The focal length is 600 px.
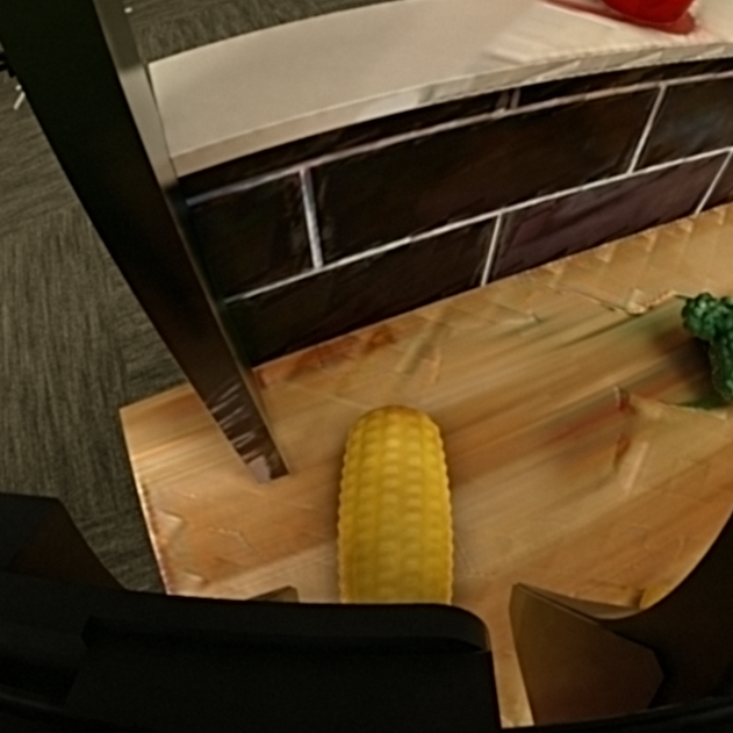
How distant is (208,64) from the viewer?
0.140 metres

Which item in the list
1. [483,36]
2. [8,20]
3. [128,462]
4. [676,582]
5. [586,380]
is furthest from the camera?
[128,462]

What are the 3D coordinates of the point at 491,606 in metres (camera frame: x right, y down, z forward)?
(0.041, 0.081, 0.188)

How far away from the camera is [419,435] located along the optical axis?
0.187 meters

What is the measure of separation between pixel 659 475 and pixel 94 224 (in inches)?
8.09

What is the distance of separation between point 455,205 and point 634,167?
3.20 inches

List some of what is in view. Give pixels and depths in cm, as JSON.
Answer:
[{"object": "yellow corn", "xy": [410, 561], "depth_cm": 16.6}]

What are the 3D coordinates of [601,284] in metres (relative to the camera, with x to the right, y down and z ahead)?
(0.102, -0.036, 0.245)

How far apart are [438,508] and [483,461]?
4.0 cm

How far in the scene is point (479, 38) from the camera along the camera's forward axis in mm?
143

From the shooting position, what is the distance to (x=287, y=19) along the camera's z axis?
128.8cm

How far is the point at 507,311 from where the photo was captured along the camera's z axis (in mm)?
239

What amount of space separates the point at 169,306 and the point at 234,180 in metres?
0.054

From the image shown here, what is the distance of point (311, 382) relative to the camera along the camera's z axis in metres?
0.227

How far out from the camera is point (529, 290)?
0.800 feet

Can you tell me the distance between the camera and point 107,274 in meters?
0.945

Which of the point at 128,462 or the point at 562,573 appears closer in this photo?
the point at 562,573
